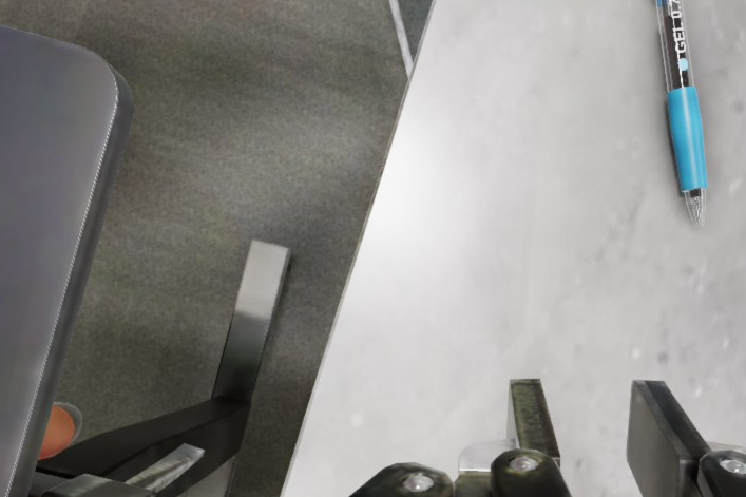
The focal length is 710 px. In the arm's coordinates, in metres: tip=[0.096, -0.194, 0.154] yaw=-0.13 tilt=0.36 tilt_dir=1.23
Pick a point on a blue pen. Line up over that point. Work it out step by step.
Blue pen: pixel (678, 92)
Going straight down, the gripper lands at: (512, 384)
Gap right in the picture ≈ 0.064 m
Gap up in the picture ≈ 0.114 m
Picture right, in the arm's axes = (cos(yaw), sin(yaw)) = (cos(-0.13), sin(-0.13)) = (0.992, -0.130)
Picture up, in the arm's axes = (-sin(yaw), cos(yaw)) = (0.130, 0.992)
Move = gap right · picture right + gap up · picture up = 0.064 · (0.992, -0.130) + 0.114 · (0.130, 0.992) = (0.078, 0.105) m
New position = tip + move = (0.096, -0.194) + (0.078, 0.105) = (0.174, -0.089) m
Length of the move = √(0.078² + 0.105²) = 0.131 m
Already lined up (within 0.02 m)? 0.131 ≥ 0.02, so no
